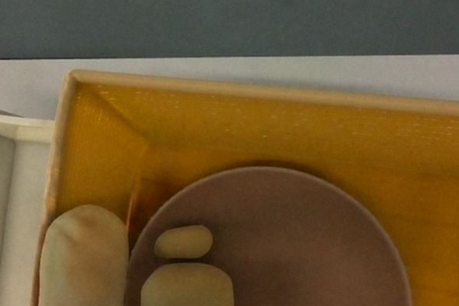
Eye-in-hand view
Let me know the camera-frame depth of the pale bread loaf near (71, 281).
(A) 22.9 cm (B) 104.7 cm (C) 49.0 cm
A
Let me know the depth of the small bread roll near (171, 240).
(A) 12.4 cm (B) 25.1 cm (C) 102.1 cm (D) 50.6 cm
B
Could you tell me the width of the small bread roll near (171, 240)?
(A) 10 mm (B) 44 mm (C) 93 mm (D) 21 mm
D
